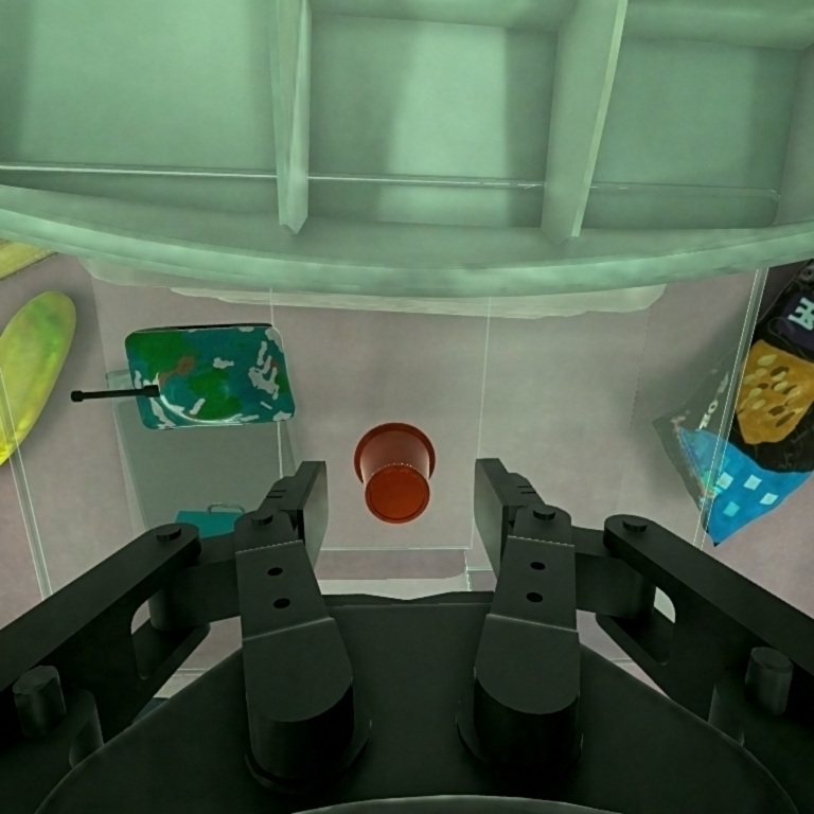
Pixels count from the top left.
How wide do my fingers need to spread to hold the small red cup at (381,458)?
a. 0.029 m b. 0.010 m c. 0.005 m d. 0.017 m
a

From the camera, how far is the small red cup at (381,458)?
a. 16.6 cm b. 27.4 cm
a

